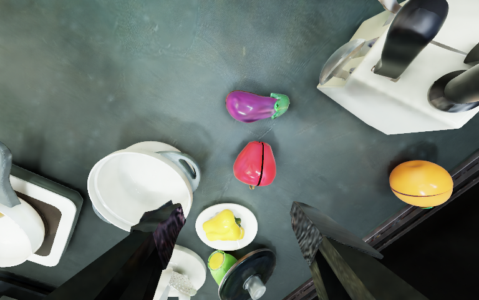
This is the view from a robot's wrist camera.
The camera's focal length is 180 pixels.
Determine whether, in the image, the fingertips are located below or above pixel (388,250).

The fingertips appear above pixel (388,250) in the image.

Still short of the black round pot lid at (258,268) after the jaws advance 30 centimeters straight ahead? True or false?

False

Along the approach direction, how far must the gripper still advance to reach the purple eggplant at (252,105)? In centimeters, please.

10.9 centimeters forward.

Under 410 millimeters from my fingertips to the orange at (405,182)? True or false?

True

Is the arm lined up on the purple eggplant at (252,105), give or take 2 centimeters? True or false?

False

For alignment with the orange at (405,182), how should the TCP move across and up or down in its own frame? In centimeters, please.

It's 20.8 centimeters right and 5.1 centimeters down.

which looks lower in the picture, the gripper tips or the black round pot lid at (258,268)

In the picture, the black round pot lid at (258,268) appears lower than the gripper tips.

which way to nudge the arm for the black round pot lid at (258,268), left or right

From what I can see, right.

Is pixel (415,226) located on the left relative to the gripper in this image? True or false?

False

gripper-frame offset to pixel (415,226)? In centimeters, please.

The gripper should go 27.9 centimeters right, 14.7 centimeters down and 12.8 centimeters forward.

